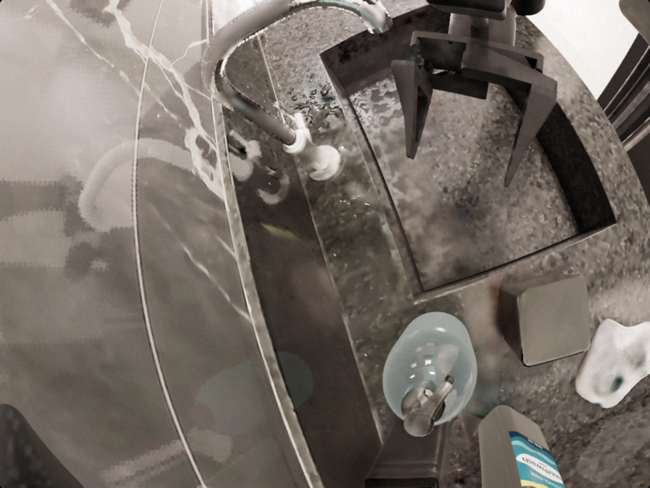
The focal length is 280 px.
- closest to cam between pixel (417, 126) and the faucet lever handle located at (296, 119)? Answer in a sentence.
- Comparing pixel (417, 126) with the faucet lever handle located at (296, 119), the nearer to the camera is pixel (417, 126).
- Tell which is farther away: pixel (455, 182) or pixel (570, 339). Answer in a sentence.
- Between pixel (455, 182) and pixel (570, 339), the object deeper in the scene is pixel (455, 182).
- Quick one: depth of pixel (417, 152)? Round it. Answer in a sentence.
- The estimated depth of pixel (417, 152) from the camera is 16 inches.
